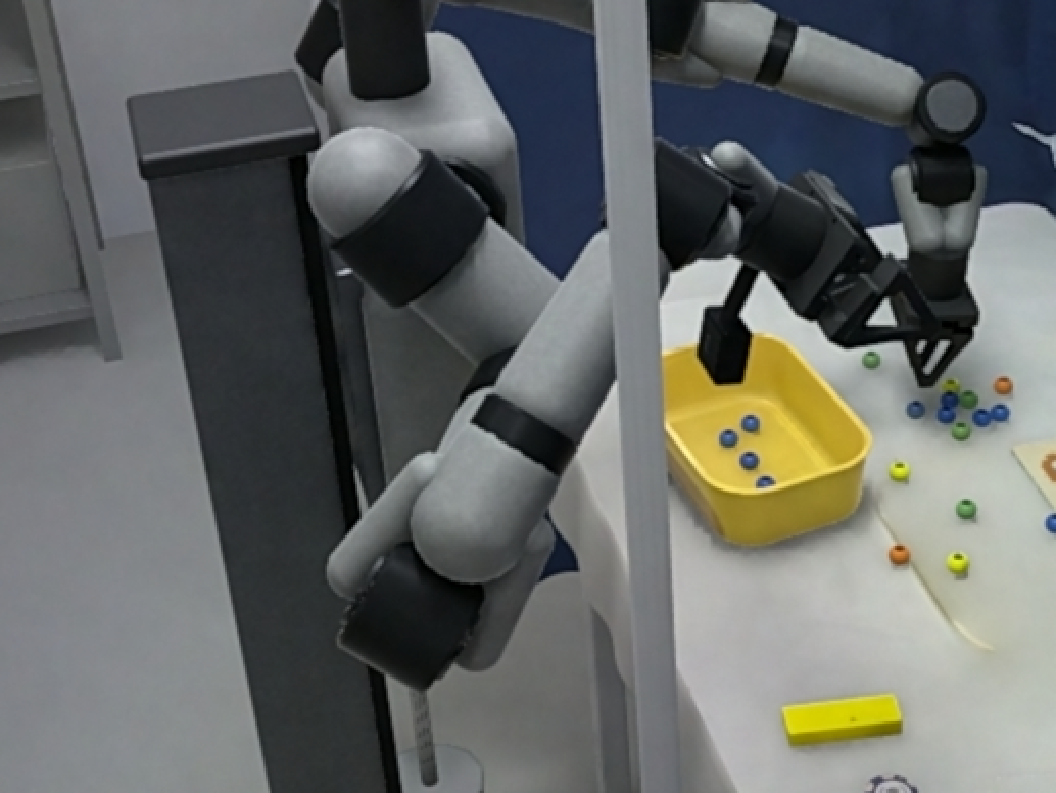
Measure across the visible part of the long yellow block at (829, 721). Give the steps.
Physical size ≈ 9.1 cm
Opposite edges: (784, 727), (900, 713)
Size in pixels = sqrt((900 - 784)^2 + (727 - 713)^2) = 117 px
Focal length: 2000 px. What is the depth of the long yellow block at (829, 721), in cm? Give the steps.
Distance from the camera = focal length * physical size / size in pixels = 2000 * 9.1 / 117 = 155.6 cm
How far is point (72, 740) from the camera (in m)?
2.672
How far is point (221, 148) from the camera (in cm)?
139.1
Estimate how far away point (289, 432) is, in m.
1.532
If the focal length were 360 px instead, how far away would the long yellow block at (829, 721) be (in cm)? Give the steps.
Distance from the camera = focal length * physical size / size in pixels = 360 * 9.1 / 117 = 28.0 cm
